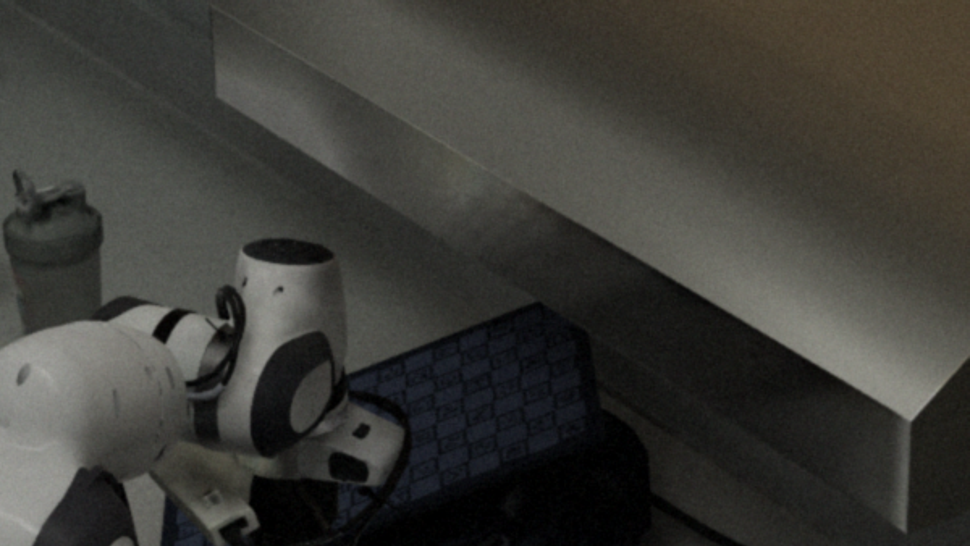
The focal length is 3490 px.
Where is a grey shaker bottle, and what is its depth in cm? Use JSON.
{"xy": [54, 217], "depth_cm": 315.4}
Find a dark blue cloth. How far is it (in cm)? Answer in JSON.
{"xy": [576, 487], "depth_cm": 293.0}
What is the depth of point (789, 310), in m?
1.97
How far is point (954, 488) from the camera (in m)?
1.91
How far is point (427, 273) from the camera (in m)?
3.48
